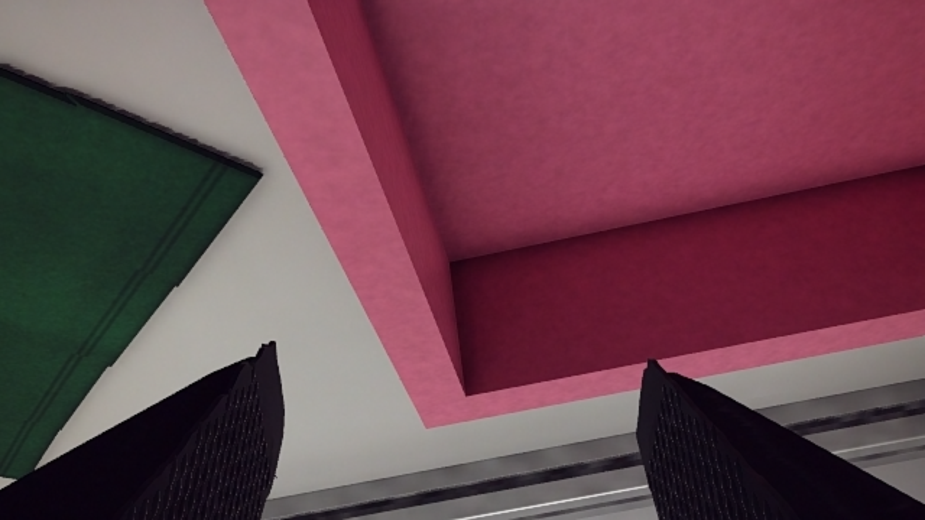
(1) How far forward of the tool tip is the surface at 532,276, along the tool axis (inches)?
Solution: 9.4 inches
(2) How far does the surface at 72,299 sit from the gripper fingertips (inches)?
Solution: 12.8 inches
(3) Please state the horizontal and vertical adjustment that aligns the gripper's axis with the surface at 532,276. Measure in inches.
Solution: right by 1.3 inches, then down by 4.6 inches
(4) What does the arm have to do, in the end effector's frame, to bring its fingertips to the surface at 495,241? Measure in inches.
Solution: right by 0.6 inches, then down by 4.1 inches, then forward by 9.9 inches
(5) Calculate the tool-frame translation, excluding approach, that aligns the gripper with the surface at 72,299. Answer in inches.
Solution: left by 7.1 inches, then down by 5.0 inches
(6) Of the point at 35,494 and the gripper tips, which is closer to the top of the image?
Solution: the gripper tips
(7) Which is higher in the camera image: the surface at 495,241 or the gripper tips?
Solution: the surface at 495,241
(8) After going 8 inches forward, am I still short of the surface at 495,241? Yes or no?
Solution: yes
